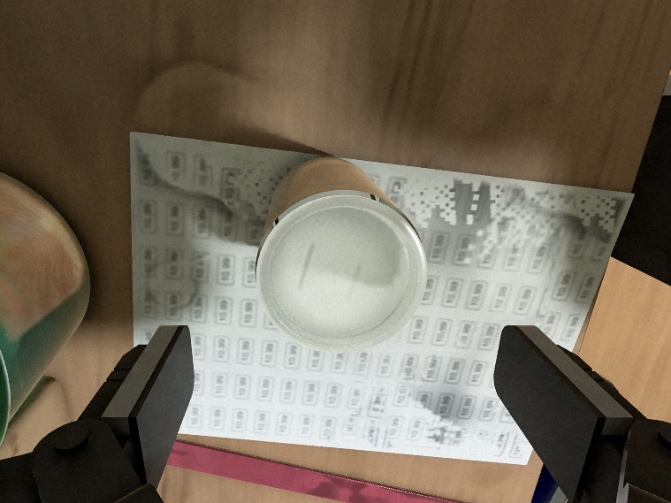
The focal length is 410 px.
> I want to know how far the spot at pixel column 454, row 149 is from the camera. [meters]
Approximately 0.244 m.
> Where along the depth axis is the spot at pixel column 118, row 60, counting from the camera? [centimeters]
I'd estimate 21.1 cm.
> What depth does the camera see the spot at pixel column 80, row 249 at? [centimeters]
Maybe 23.7 cm.
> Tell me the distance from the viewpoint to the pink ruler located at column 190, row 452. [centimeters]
The pink ruler located at column 190, row 452 sits about 30.1 cm away.
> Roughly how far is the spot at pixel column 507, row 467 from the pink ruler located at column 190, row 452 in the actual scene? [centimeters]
24.5 cm or so.
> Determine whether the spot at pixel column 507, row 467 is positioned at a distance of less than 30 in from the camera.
Yes
